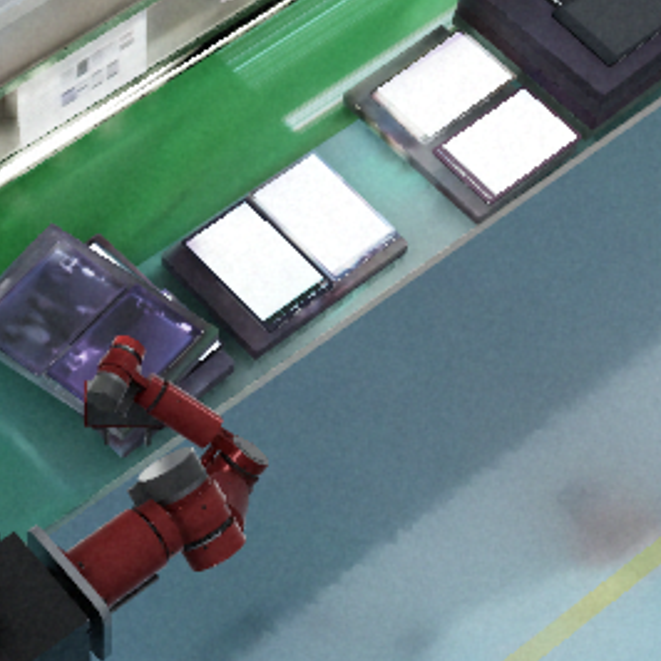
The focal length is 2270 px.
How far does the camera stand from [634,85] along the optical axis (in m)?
4.457

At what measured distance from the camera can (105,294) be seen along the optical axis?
413.4cm

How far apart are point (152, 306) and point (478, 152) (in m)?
0.739

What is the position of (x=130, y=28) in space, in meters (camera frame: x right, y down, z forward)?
(-0.376, -0.568, 4.270)

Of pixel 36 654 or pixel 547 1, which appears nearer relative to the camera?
pixel 36 654

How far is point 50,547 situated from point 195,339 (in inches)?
32.98

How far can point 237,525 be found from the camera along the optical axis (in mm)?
3500

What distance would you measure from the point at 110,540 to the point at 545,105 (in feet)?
5.024

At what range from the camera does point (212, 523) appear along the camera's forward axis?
3458 mm

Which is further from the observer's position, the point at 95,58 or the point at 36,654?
the point at 95,58

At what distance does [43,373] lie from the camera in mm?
4044

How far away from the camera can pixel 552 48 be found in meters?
4.417

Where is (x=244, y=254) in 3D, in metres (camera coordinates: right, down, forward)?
(-0.161, -0.142, 4.251)

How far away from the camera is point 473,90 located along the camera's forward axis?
14.756 feet

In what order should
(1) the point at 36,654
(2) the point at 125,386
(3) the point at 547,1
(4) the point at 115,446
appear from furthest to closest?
(3) the point at 547,1, (4) the point at 115,446, (2) the point at 125,386, (1) the point at 36,654

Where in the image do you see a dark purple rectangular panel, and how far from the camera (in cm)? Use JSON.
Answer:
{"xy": [33, 316], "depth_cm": 409.7}

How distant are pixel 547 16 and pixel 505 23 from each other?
0.271ft

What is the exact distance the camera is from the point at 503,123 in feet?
14.641
